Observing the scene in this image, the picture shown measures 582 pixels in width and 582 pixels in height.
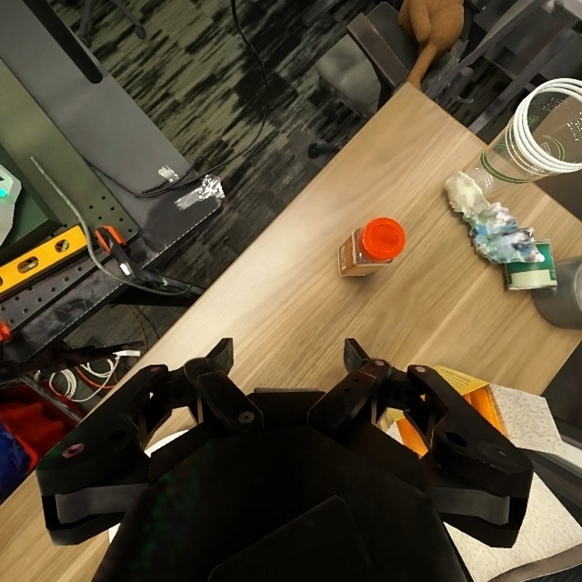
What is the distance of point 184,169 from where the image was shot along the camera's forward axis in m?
0.400

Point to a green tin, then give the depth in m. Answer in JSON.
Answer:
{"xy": [530, 275], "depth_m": 0.288}

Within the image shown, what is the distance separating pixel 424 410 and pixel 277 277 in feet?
0.781

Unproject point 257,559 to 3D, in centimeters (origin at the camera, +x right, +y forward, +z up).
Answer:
(-0.3, 2.2, -2.7)

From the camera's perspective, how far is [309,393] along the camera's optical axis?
0.097 m

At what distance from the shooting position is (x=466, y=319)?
12.60 inches

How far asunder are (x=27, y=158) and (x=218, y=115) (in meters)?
1.464

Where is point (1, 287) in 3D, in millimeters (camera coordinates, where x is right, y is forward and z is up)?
(-445, 338, 5)

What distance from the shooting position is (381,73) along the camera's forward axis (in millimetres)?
774

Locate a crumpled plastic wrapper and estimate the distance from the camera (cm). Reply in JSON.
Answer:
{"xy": [497, 236], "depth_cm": 29.8}

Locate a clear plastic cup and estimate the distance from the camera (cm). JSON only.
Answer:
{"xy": [515, 170], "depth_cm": 25.2}

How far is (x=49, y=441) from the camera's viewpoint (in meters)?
1.028

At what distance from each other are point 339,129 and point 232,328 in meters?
1.707

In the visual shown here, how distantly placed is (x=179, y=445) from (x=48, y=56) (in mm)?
735

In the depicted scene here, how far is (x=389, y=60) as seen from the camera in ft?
2.505

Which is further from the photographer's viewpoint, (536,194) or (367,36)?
(367,36)

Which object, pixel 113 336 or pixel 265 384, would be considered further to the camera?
pixel 113 336

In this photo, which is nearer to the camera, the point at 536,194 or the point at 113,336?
the point at 536,194

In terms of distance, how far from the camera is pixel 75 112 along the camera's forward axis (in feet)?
1.331

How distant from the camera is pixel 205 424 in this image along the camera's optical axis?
3.14 inches
